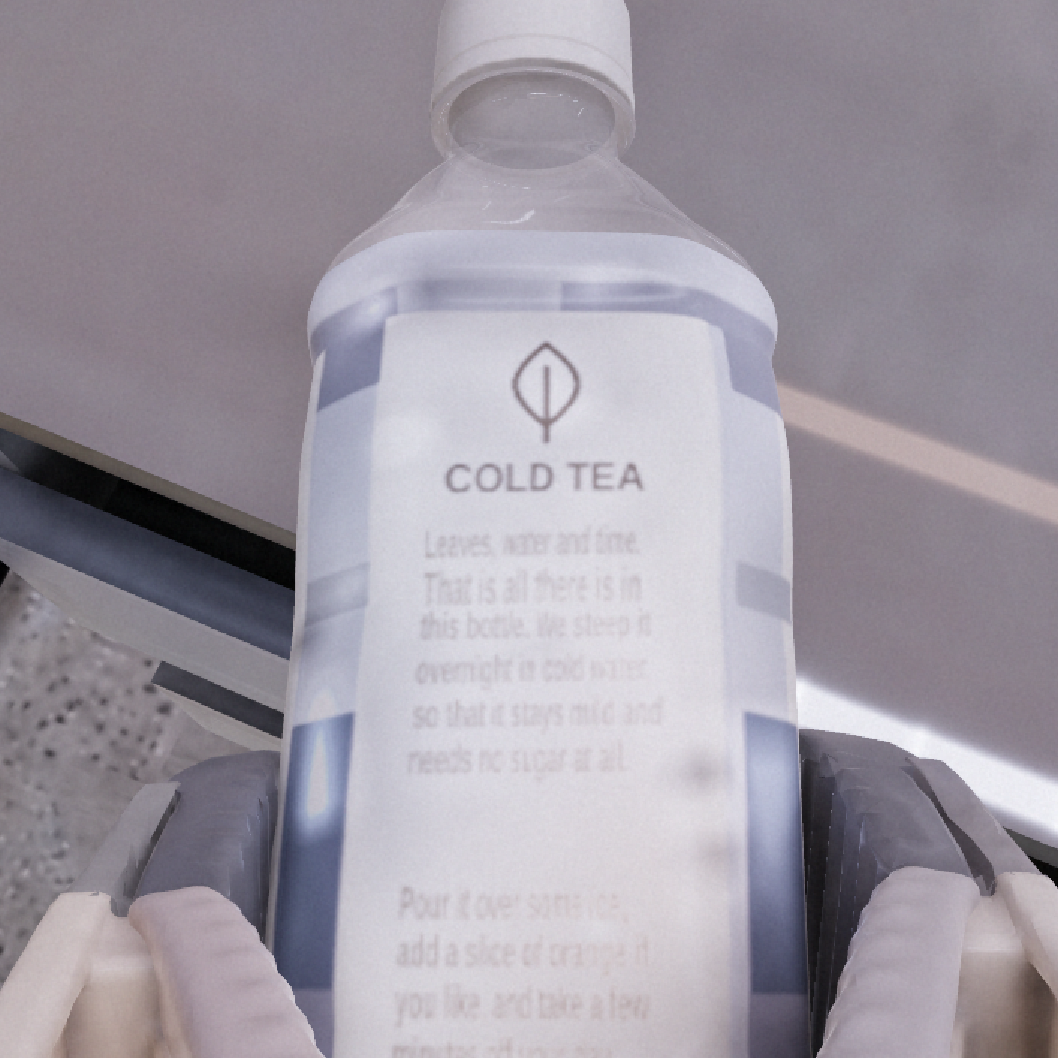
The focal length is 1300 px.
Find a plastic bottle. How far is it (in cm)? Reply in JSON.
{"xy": [563, 433], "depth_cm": 15.2}
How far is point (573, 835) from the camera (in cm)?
13.3
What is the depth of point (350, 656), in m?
0.146
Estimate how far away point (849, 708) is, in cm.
25.4
